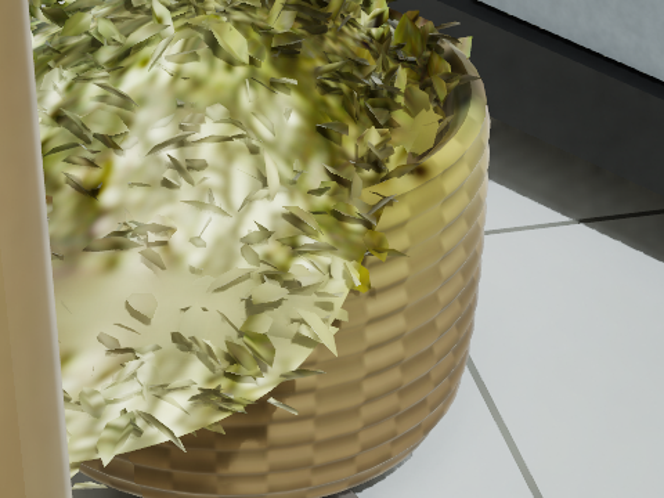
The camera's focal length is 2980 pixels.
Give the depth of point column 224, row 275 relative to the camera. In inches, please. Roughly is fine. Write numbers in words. Thirty-five inches.
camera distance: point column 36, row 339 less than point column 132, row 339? Yes.
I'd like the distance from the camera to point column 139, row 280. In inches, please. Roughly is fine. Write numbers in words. Thirty-five inches.
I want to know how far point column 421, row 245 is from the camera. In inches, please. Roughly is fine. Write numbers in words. Thirty-eight inches.
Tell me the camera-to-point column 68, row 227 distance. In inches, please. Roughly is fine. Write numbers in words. Thirty-five inches.
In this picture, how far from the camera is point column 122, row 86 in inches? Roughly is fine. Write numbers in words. Thirty-seven inches.
